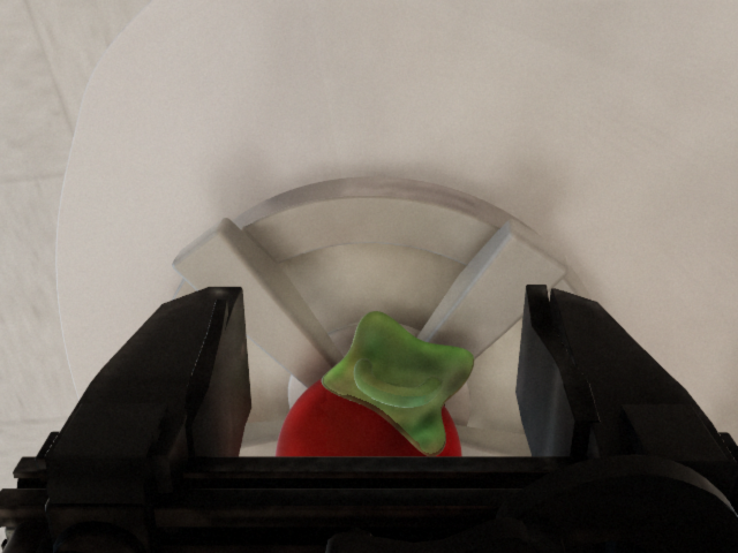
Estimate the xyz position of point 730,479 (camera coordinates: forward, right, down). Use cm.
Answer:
(9.4, 4.4, 2.5)

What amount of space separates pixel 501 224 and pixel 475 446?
62mm

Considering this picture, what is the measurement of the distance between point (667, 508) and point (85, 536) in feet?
0.228

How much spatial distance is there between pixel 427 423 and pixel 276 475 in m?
0.077

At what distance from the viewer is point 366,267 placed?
0.209 meters

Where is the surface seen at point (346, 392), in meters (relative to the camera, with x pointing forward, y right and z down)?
(0.180, -0.005, 0.027)

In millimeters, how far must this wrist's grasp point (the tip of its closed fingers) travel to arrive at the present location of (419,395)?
37

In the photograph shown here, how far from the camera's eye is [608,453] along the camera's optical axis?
0.100m

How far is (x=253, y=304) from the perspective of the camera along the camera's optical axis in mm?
193

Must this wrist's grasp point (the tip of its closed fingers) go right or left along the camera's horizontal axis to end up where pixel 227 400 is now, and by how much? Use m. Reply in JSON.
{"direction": "left", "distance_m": 0.026}

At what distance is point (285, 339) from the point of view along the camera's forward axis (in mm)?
198

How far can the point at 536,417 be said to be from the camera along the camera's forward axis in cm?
13.1

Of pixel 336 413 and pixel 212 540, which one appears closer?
pixel 212 540

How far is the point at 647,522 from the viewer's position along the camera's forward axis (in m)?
0.089

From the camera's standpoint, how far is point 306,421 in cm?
18.3

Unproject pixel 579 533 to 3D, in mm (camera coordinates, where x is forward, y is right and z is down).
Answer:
(90, 25, 30)

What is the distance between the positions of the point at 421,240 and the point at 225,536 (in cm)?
10.7

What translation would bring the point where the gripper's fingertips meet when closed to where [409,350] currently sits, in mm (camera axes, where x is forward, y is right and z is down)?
(45, 7, 4)

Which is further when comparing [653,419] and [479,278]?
[479,278]

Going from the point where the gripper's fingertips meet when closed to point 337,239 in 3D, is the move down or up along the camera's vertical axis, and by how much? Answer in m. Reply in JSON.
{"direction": "up", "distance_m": 0.023}

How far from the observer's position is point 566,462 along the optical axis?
0.348 feet

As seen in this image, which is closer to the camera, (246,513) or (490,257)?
(246,513)

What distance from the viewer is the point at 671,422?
102mm
